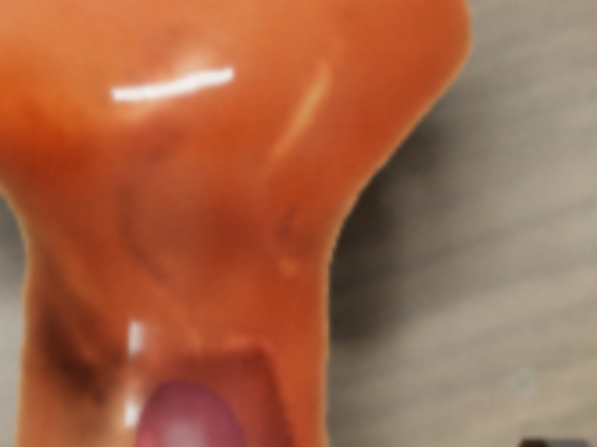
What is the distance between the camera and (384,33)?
145 mm

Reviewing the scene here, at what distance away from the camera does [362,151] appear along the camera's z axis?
15.0cm

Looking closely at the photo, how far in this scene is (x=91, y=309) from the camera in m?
0.154

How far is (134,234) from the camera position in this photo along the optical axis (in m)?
0.147

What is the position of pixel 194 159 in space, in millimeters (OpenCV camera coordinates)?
(-12, -8, 140)

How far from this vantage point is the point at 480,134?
19.8cm

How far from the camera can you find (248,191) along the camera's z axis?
0.144 meters

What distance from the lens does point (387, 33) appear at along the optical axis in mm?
145

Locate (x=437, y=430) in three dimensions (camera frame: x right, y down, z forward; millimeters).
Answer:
(23, 35, 210)

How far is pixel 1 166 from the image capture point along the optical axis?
0.482 feet

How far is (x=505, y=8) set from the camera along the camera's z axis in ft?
0.636
